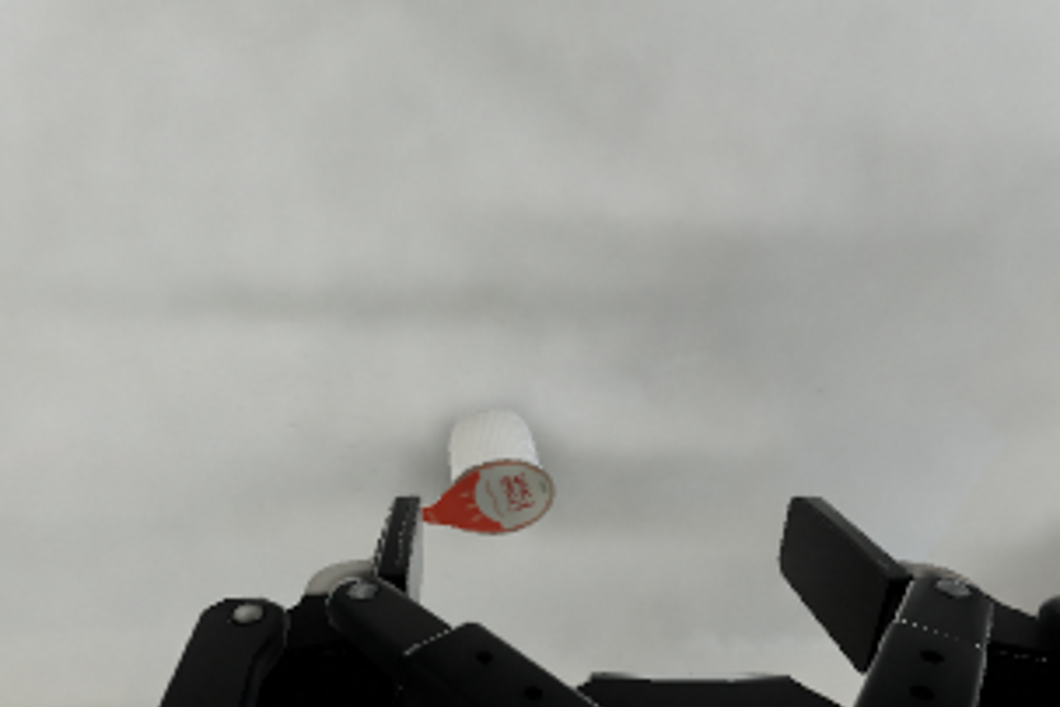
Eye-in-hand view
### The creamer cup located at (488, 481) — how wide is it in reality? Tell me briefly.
About 34 mm, judging by the image.

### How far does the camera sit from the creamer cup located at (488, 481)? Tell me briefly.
Depth: 205 mm.

